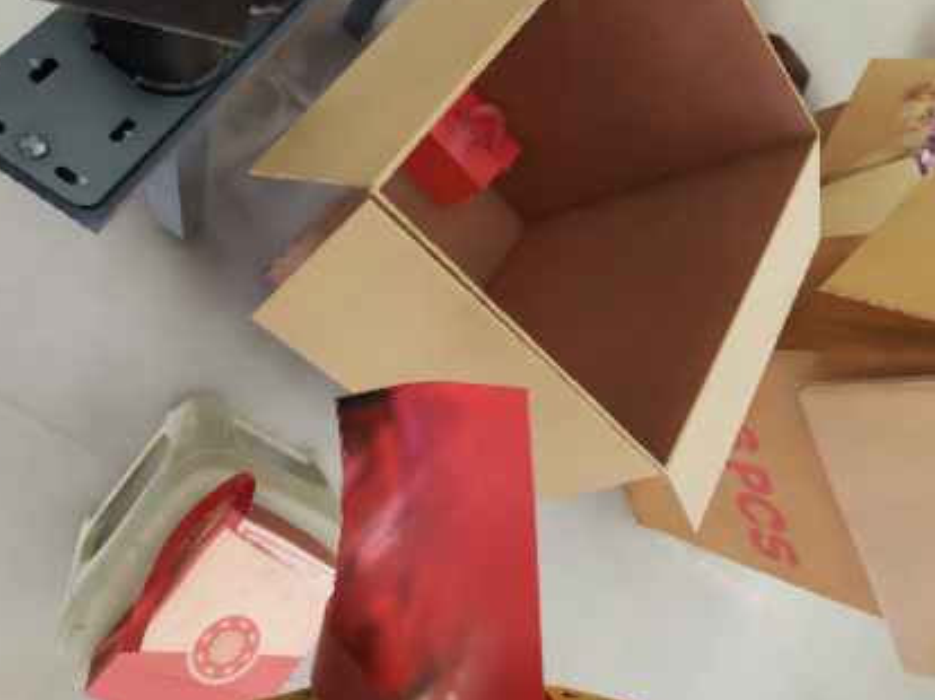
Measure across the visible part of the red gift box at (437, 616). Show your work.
Actual size: about 5.6 cm
Opposite edges: (323, 622), (541, 612)
Size in the image = sqrt((541 - 323)^2 + (622 - 612)^2) = 218 px
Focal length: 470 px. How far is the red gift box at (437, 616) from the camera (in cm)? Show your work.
Depth = focal length * actual size / size in the image = 470 * 5.6 / 218 = 12.1 cm
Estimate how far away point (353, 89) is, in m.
0.396
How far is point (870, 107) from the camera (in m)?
1.214
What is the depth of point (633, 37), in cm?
55.9
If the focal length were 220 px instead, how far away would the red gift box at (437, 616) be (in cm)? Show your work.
Depth = focal length * actual size / size in the image = 220 * 5.6 / 218 = 5.7 cm
